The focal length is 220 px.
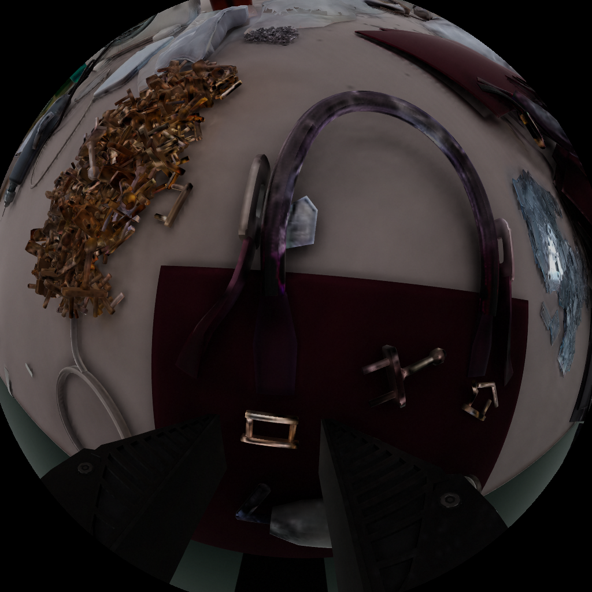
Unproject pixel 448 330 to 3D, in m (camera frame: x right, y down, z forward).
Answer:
(0.071, 0.016, 0.083)

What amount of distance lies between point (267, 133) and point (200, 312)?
0.100m

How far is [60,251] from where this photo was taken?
6.9cm

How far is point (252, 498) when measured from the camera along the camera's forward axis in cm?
6.8

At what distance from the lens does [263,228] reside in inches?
2.96

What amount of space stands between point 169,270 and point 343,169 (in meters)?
0.095

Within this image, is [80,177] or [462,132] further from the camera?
[462,132]

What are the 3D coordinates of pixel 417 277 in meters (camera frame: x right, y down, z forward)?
(0.056, -0.009, 0.089)

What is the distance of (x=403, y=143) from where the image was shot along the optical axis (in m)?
0.095

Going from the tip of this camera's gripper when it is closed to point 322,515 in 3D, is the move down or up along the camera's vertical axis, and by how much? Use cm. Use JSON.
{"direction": "down", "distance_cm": 4.1}

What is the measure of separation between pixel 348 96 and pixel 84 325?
0.626 feet

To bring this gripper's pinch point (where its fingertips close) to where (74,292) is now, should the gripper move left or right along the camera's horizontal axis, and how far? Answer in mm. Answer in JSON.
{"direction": "left", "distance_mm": 93}

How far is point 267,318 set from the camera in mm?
79

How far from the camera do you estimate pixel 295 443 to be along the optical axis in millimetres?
76

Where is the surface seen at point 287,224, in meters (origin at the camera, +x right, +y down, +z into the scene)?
(-0.003, -0.027, 0.079)

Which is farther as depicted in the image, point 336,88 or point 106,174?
point 336,88

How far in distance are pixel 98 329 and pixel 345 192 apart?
0.152 metres

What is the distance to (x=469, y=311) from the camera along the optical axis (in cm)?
8.4

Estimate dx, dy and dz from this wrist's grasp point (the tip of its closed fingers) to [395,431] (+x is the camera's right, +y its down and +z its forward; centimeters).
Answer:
(5.6, 0.6, 1.1)

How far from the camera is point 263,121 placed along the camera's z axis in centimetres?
9.6

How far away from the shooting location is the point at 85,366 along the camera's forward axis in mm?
84

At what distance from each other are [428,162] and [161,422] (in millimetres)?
201

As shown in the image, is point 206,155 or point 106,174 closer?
point 106,174

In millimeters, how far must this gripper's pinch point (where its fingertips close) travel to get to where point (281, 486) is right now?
37

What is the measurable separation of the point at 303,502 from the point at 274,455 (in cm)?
3.2
